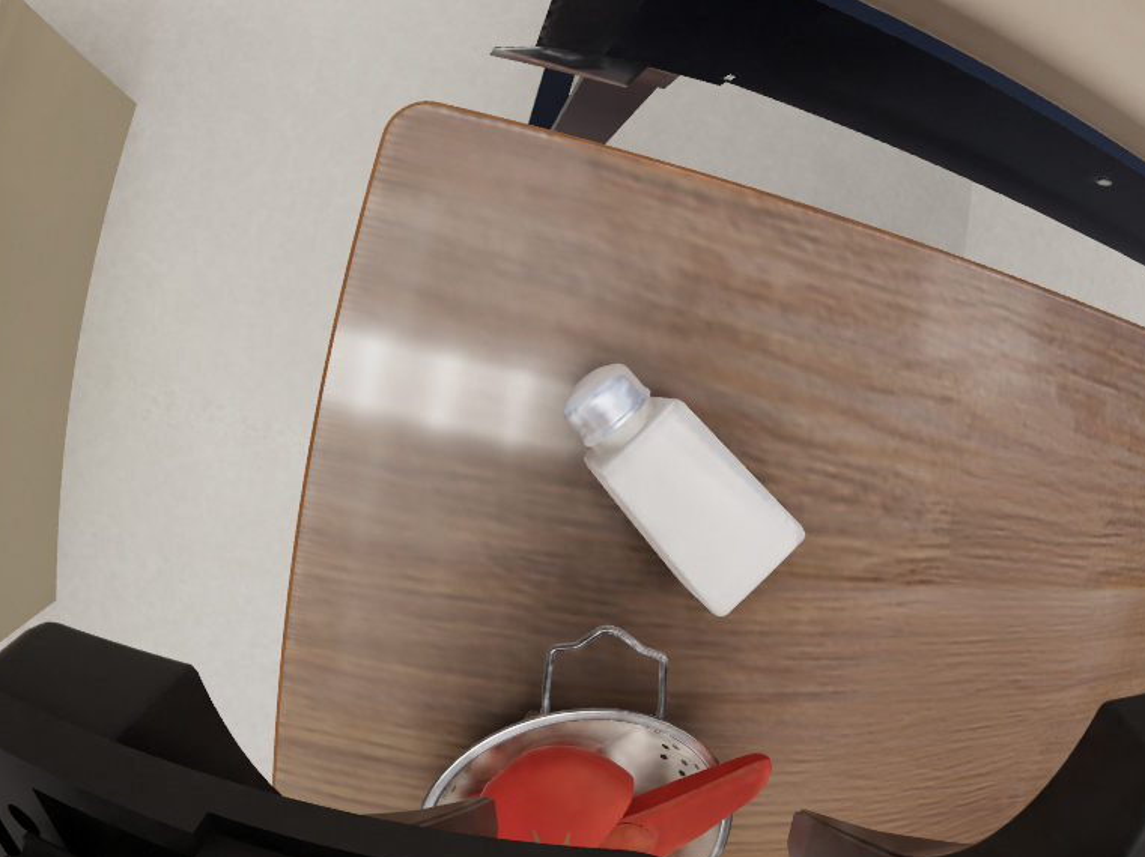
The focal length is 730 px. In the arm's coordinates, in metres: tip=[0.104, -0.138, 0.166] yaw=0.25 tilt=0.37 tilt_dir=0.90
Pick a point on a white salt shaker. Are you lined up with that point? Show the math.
White salt shaker: at (640, 471)
Spot straight below the gripper: (566, 653)
Gap right in the image ≈ 0.015 m
Gap up in the image ≈ 0.067 m
Image right, in the arm's axes = (cos(yaw), sin(yaw)) = (cos(0.25), sin(0.25)) = (0.969, 0.247)
Image up, in the arm's axes = (-sin(yaw), cos(yaw)) = (-0.247, 0.969)
Move = gap right · image right + gap up · image up = 0.015 · (0.969, 0.247) + 0.067 · (-0.247, 0.969) = (-0.002, 0.069) m
Target = tip + move = (0.104, -0.138) + (-0.002, 0.069) = (0.102, -0.069) m
Distance to move = √((-0.002)² + 0.069²) = 0.069 m
Lined up (within 0.02 m)? 0.069 ≥ 0.02, so no
